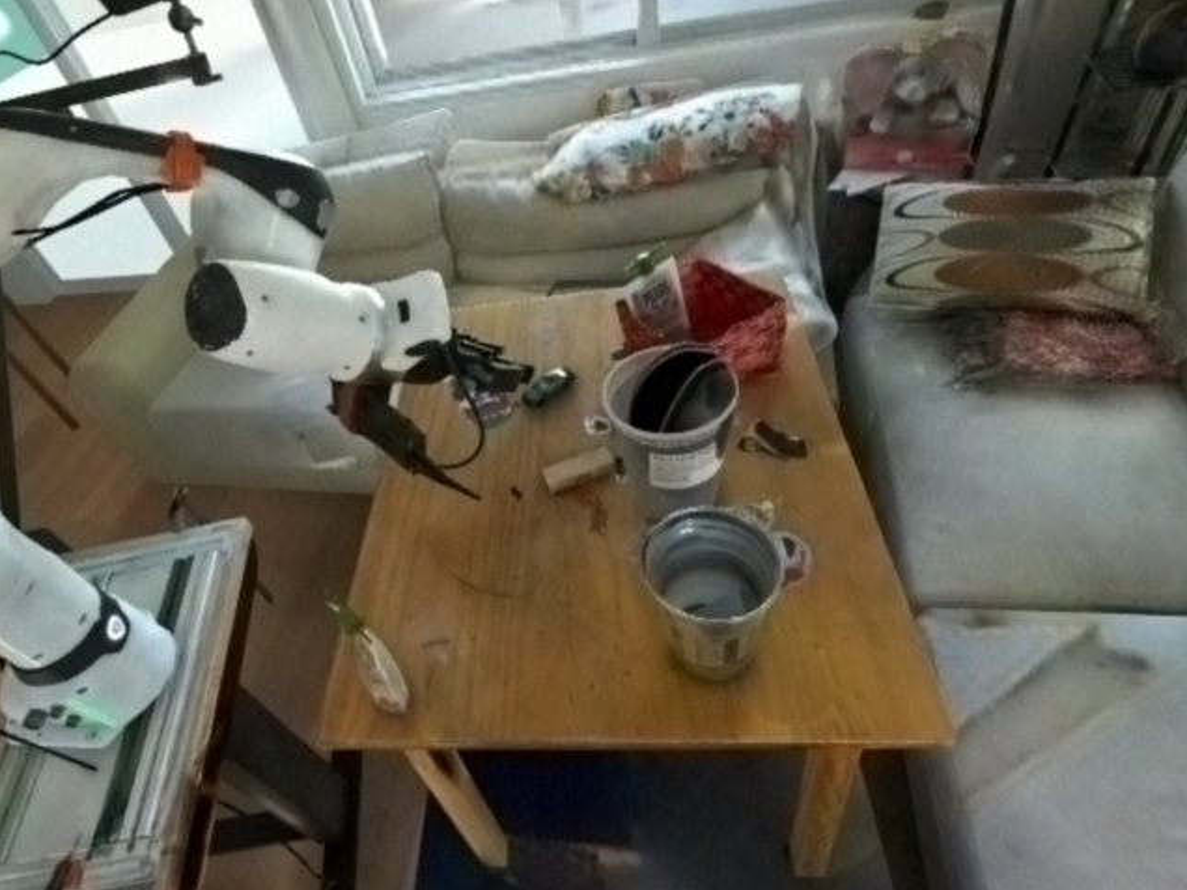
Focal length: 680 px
(1) How wide should I open the fingers to get around the patterned cushion at 1023,254?
Solution: About 0.9 ft
(2) Report the depth value at the patterned cushion at 1023,254.
Solution: About 4.5 ft
